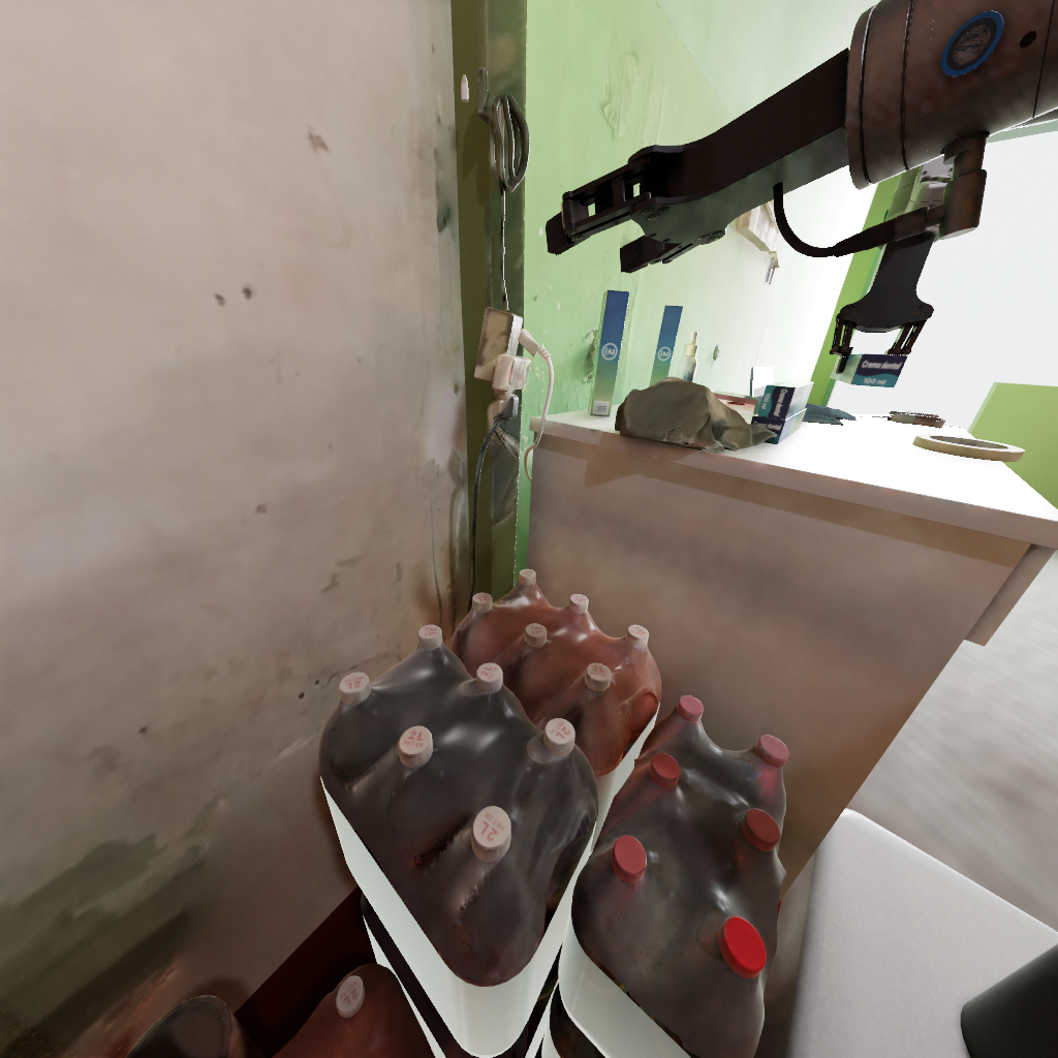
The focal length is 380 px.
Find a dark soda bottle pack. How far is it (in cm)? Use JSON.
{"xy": [472, 790], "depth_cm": 34.8}
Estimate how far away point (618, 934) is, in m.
0.332
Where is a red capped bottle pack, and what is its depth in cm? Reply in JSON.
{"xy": [665, 859], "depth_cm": 35.5}
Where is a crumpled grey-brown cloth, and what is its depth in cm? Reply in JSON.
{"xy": [685, 410], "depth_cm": 45.8}
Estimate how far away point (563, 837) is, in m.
0.343
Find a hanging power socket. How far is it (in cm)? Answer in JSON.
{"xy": [503, 366], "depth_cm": 47.7}
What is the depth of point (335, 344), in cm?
44.1
